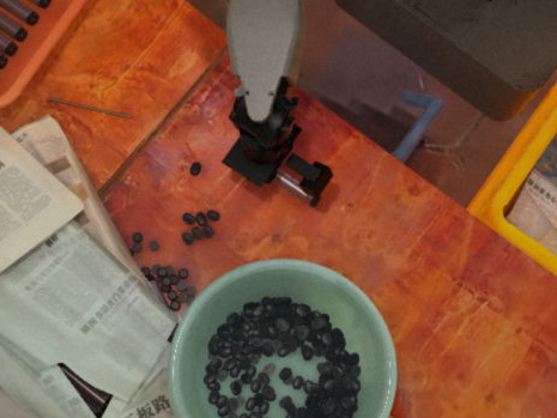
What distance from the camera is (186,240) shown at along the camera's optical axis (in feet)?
4.91

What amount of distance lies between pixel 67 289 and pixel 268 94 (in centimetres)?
40.6

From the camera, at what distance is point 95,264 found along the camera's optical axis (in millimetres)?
1436

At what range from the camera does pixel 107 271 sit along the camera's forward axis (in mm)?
1434

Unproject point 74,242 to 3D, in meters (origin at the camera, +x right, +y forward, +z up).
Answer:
(-0.284, 1.444, -0.047)

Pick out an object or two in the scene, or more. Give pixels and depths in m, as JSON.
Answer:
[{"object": "newspaper sheet", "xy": [104, 333], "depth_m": 1.401}]

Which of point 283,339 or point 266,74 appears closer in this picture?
point 266,74

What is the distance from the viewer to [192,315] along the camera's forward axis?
1.38m

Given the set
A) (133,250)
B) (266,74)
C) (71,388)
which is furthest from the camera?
(133,250)

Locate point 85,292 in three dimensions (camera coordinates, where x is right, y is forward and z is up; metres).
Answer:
(-0.265, 1.419, -0.115)

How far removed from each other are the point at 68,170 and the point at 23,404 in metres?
0.34

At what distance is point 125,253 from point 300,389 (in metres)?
0.32

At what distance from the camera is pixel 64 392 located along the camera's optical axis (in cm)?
137.6

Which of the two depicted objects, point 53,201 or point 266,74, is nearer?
point 266,74

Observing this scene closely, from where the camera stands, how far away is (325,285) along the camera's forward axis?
1420mm

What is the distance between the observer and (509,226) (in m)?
1.60

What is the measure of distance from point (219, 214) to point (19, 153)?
0.29m

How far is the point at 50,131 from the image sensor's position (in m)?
1.50
